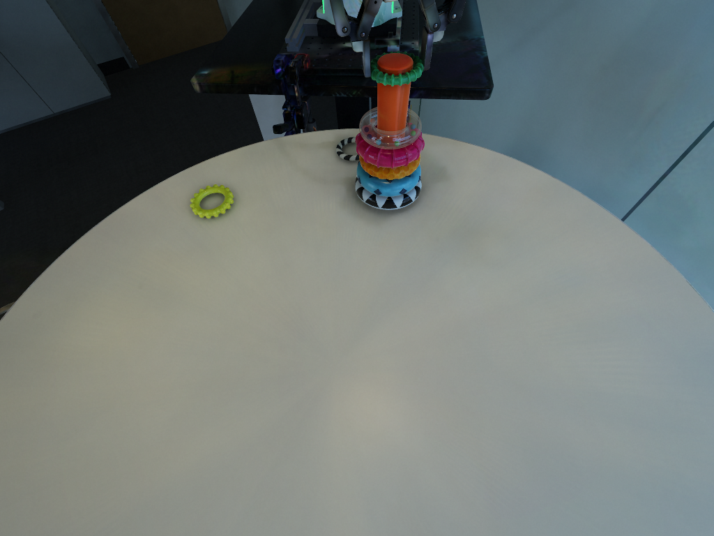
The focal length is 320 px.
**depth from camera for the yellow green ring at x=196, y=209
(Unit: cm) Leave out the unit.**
50.8

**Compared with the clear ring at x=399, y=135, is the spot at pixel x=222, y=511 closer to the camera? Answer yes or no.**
Yes

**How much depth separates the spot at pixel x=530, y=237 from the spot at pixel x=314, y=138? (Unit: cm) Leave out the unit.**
15.2

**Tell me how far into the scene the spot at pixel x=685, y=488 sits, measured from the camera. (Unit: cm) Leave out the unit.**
29.5

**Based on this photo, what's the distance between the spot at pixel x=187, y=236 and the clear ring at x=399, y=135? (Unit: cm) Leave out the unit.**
34.4

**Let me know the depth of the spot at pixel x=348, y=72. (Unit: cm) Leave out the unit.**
66.3

